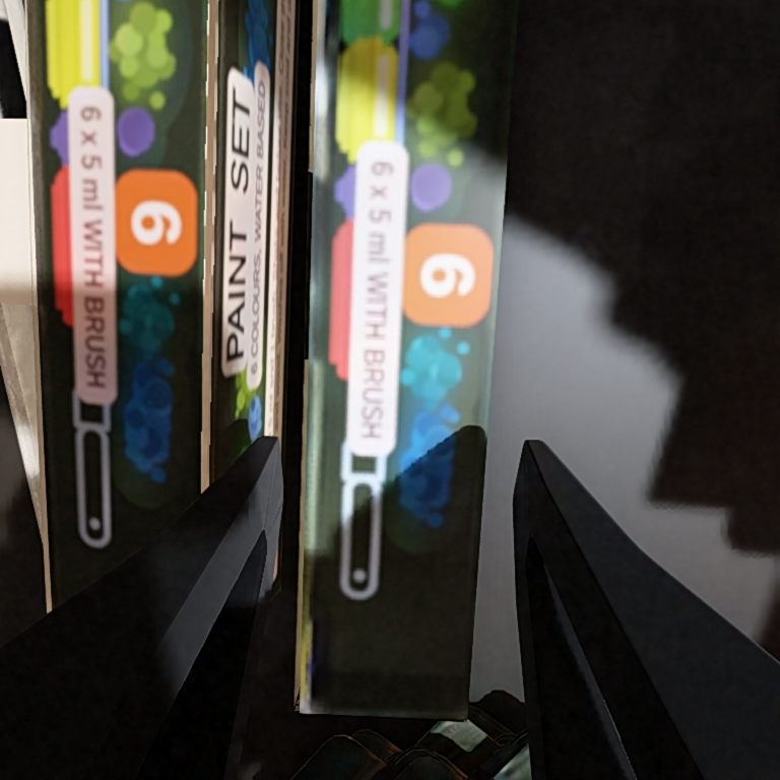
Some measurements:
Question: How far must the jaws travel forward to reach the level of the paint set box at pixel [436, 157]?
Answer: Looks like 0.038 metres.

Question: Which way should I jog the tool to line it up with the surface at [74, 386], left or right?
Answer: Left, that's it.

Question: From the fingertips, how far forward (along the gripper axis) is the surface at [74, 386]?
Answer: Something like 0.017 metres.

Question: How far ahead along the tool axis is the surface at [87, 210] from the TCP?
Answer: 0.031 metres more.

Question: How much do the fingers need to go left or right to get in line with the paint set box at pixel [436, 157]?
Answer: Should be 0.005 metres to the right.

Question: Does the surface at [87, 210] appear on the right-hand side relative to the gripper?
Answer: no

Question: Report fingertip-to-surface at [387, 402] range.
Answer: Roughly 0.017 metres.

